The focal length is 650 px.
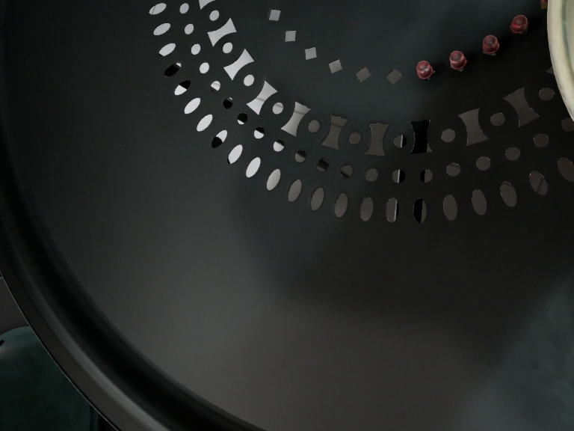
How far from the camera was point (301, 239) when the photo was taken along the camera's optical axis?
25.9cm

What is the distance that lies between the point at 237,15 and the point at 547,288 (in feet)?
0.556

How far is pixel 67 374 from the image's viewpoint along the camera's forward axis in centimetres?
28.1

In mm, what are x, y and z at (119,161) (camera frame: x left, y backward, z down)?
(77, -298, -25)

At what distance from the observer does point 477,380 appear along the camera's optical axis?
22.7 cm

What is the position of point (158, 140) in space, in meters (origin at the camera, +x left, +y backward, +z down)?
(0.058, -0.292, -0.034)

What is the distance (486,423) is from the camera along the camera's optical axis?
0.224m

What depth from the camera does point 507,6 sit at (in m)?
0.240

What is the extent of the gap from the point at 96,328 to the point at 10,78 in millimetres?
139

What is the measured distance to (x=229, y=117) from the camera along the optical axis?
0.916 feet

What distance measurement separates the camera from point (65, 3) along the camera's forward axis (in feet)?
1.060

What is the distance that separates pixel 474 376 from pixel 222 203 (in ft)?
0.398

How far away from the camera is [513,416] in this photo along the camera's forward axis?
0.727ft

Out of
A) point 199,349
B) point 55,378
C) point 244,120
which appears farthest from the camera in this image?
point 55,378

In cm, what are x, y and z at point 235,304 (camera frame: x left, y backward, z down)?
(2.1, -26.7, 3.6)

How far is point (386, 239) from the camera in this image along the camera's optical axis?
246 millimetres

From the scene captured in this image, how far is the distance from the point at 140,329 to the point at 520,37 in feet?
0.633

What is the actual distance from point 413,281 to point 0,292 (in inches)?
35.20

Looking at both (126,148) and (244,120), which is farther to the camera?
(244,120)

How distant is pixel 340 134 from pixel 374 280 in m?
0.059

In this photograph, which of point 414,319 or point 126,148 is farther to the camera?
point 126,148

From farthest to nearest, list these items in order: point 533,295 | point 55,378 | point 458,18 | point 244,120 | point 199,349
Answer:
point 55,378 → point 244,120 → point 199,349 → point 458,18 → point 533,295

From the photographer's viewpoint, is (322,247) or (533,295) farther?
(322,247)
